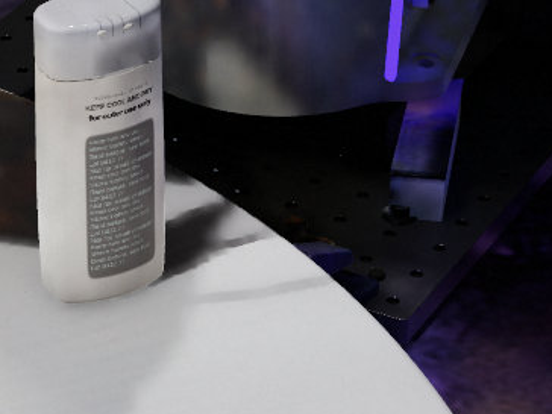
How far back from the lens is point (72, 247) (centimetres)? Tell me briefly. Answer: Looks like 107.7 cm.
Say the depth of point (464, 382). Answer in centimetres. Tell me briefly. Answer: Maybe 127.7 cm.
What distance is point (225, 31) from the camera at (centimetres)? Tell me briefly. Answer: Maybe 138.1 cm.
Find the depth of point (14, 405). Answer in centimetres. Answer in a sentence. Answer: The depth is 103.6 cm.
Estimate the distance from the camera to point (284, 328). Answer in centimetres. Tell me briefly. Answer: Maybe 108.0 cm.
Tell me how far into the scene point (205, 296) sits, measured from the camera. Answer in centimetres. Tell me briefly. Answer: Approximately 109.7 cm.
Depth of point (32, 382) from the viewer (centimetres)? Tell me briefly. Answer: Close to 104.8 cm.
